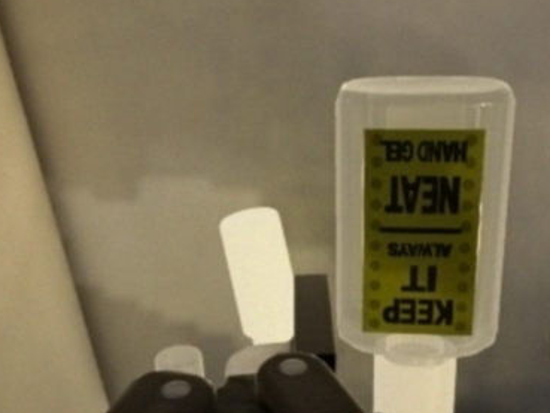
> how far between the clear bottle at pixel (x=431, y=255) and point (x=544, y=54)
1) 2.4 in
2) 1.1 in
1) 2.4 in
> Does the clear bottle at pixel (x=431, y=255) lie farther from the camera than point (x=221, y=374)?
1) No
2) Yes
1) No
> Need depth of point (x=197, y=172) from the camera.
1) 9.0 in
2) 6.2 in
1) 9.0 in
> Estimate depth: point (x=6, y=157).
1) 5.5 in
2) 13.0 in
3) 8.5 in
3) 8.5 in
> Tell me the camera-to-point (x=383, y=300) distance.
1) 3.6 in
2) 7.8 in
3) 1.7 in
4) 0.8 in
2) 7.8 in
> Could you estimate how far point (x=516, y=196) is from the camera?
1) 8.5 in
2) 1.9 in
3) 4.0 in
1) 8.5 in
